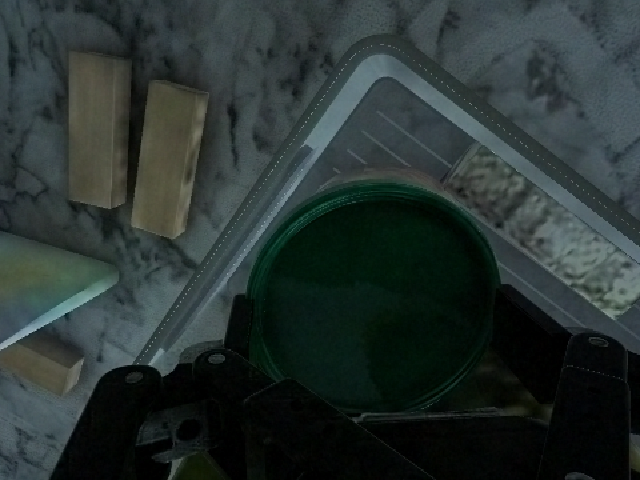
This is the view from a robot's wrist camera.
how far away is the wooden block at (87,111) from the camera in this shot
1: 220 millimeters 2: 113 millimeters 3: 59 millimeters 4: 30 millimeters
1

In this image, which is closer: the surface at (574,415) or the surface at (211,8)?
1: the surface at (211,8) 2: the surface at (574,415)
2

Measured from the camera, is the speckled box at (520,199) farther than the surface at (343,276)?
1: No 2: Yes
2

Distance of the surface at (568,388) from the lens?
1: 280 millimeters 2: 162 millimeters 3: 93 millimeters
3

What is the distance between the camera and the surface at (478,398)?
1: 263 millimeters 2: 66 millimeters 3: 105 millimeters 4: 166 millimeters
4

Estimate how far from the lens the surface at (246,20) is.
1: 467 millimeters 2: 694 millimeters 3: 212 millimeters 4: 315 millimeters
3

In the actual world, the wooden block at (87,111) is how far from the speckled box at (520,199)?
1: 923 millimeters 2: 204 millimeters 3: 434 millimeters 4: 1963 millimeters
2

